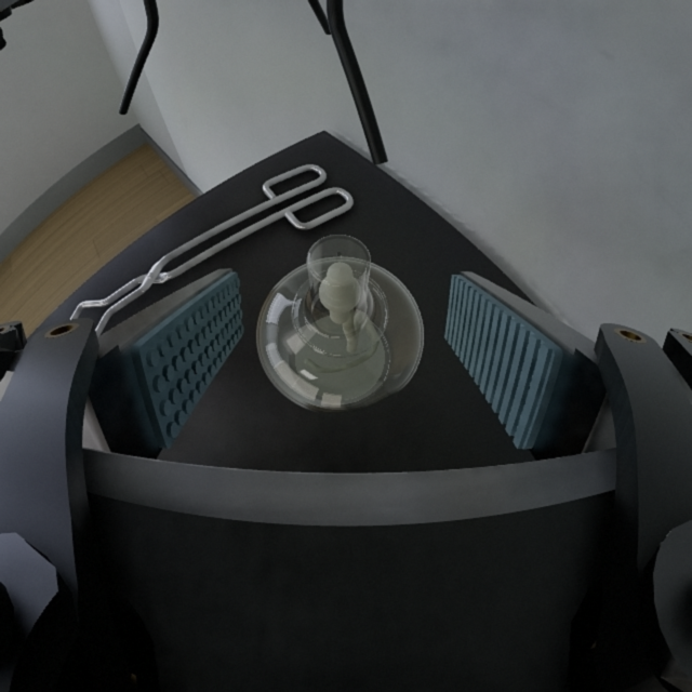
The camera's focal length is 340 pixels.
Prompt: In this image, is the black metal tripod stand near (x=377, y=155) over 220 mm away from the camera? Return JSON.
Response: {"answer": false}

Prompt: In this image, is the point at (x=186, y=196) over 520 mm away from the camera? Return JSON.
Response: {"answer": true}

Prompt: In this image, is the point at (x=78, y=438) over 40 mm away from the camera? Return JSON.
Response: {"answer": false}

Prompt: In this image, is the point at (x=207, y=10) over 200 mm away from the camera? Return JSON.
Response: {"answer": true}

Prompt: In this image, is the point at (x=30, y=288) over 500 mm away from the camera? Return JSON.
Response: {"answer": true}

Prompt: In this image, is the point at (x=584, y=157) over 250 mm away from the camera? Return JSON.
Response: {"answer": false}

